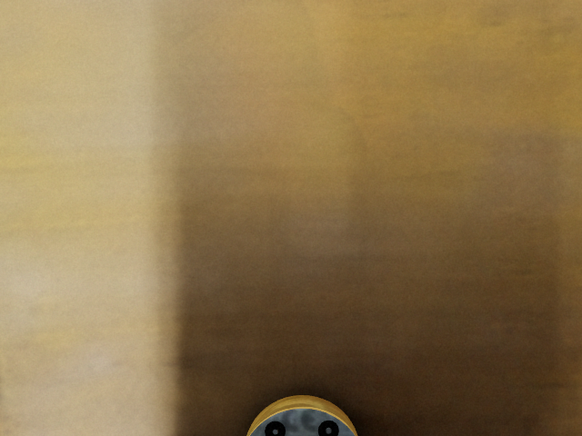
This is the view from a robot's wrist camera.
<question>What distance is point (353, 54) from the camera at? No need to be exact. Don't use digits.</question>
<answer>Sixteen centimetres.</answer>
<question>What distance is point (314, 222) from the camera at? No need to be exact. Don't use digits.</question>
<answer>Sixteen centimetres.</answer>
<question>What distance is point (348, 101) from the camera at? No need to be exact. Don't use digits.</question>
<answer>Sixteen centimetres.</answer>
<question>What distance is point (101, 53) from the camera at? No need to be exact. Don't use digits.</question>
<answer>Sixteen centimetres.</answer>
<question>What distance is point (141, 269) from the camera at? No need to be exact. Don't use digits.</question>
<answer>Sixteen centimetres.</answer>
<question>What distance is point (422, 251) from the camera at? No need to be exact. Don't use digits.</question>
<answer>Sixteen centimetres.</answer>
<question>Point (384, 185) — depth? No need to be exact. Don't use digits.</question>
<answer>Sixteen centimetres.</answer>
